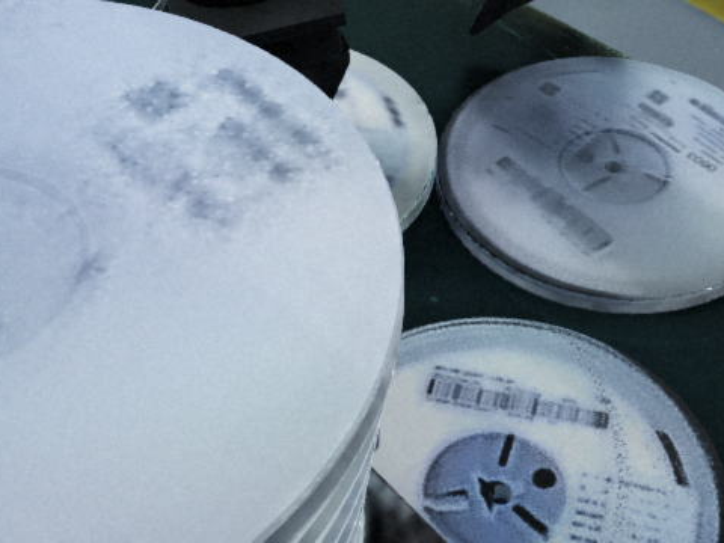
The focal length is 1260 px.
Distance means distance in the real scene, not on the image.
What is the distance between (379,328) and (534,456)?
278 millimetres

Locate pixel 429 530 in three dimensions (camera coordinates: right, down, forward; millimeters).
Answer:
(16, 61, 296)

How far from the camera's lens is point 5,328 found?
0.234m

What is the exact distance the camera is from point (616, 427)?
50.2 cm

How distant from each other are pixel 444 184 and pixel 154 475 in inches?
16.64

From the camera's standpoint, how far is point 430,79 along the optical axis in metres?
0.693

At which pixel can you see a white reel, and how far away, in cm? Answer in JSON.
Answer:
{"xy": [540, 141], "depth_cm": 64.0}

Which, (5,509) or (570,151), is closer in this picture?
(5,509)

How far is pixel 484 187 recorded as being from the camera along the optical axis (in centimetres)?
61.7

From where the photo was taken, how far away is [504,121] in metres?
0.650

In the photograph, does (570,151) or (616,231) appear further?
(570,151)

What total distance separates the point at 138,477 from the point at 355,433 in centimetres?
3.7

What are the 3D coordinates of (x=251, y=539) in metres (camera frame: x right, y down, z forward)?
(-0.018, 0.043, 0.201)

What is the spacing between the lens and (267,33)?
1.621 ft

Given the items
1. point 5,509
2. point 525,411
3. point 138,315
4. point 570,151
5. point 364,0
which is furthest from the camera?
point 364,0

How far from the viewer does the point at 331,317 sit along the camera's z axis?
23.3 centimetres

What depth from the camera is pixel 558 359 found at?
52.5 centimetres
